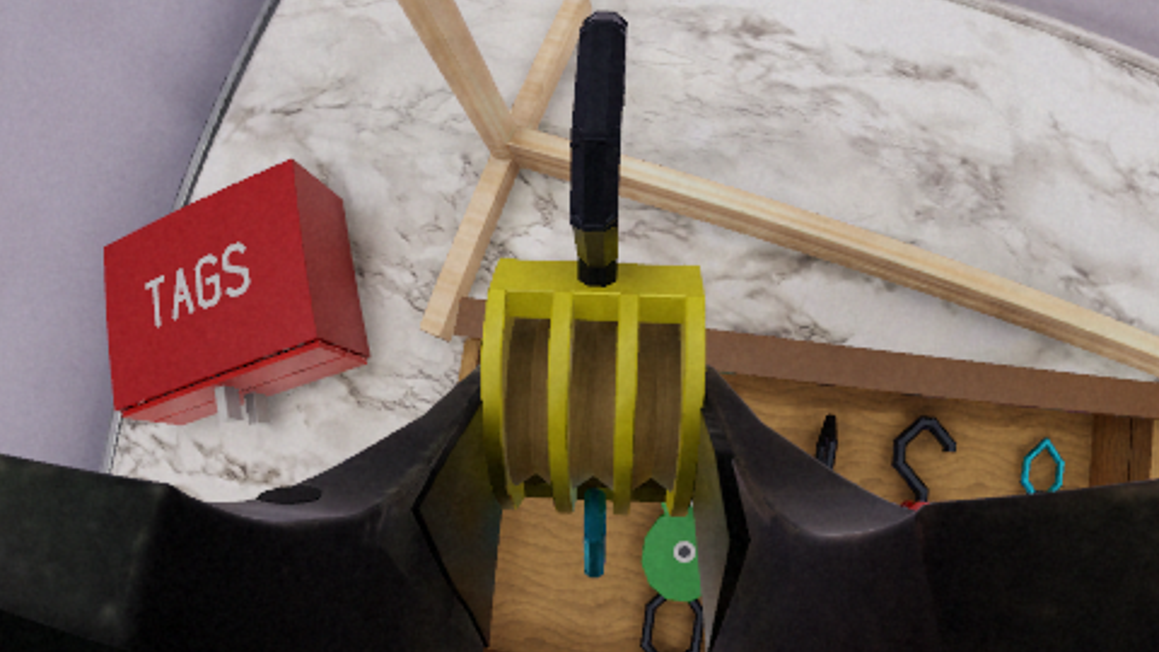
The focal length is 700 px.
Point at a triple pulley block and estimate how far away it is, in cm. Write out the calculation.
Pixel: (566, 428)
Opposite edges: (488, 293), (705, 293)
Span in the image = 705 - 488 = 217 px
Real span ~ 3.8 cm
Distance = focal length * real span / span in the image = 700 * 3.8 / 217 = 12.3 cm
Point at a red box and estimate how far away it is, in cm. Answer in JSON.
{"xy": [252, 324], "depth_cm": 37.3}
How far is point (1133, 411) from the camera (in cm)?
28.5
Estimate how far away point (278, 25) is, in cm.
51.3
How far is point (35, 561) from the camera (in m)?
0.030
